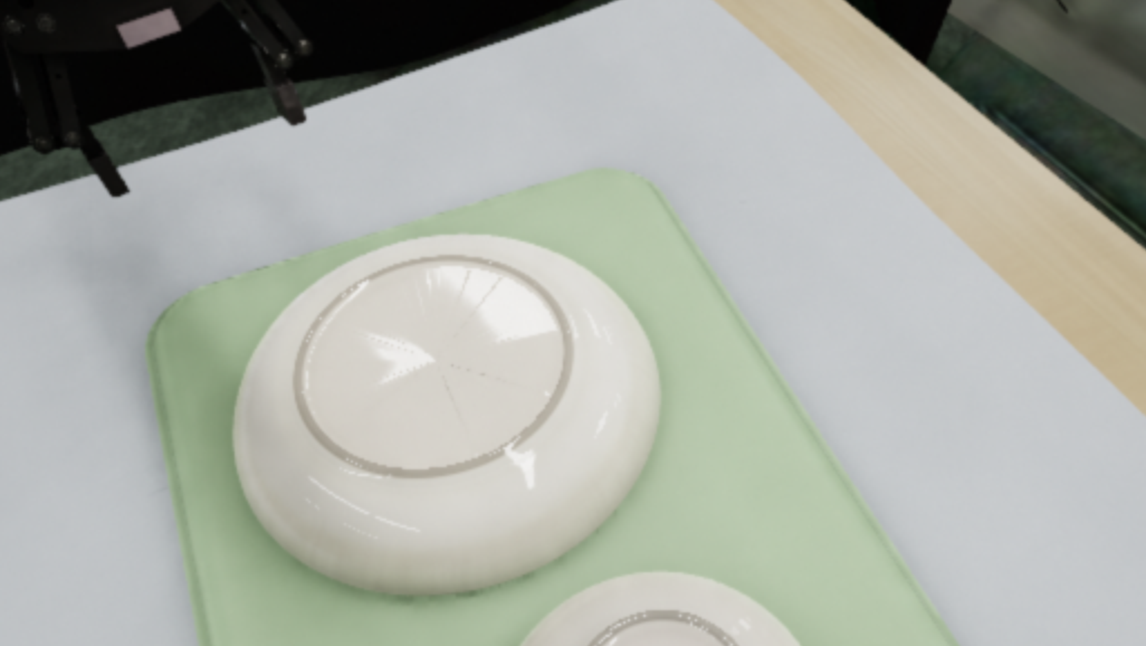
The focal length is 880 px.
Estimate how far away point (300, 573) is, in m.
0.336
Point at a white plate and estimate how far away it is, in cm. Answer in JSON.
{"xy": [418, 445], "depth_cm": 33.1}
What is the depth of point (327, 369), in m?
0.350
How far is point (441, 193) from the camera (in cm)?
46.7
